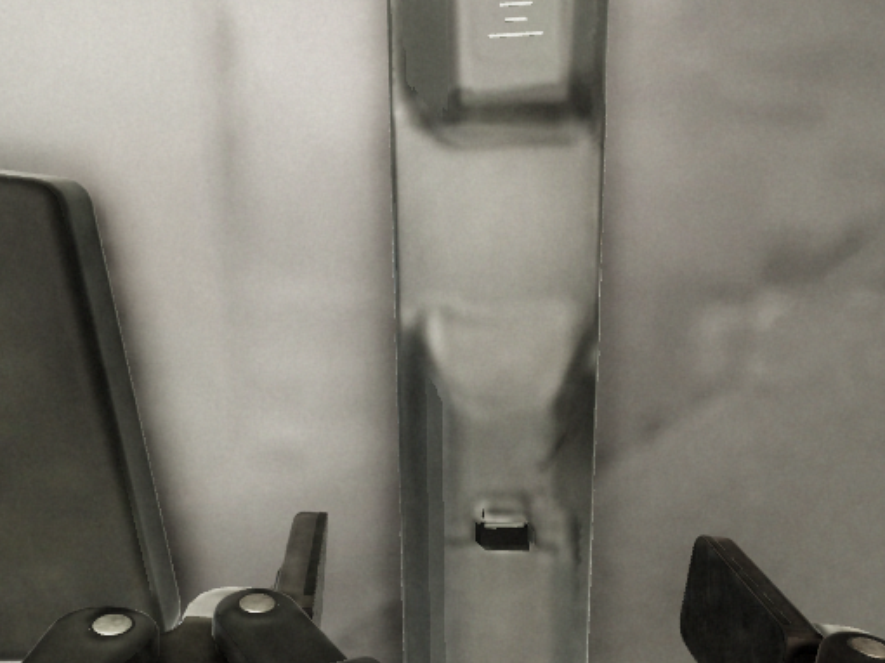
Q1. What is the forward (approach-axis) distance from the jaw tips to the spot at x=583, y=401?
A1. 0.023 m

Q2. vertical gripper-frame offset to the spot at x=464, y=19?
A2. up 0.101 m

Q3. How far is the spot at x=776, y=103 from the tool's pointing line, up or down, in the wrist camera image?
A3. up 0.088 m

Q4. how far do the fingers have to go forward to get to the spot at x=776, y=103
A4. 0.048 m

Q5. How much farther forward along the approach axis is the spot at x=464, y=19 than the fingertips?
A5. 0.021 m

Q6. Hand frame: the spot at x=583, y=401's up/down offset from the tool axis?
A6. up 0.025 m

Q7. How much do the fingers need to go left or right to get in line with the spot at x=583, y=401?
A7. right 0.020 m

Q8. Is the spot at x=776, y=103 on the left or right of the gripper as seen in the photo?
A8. right

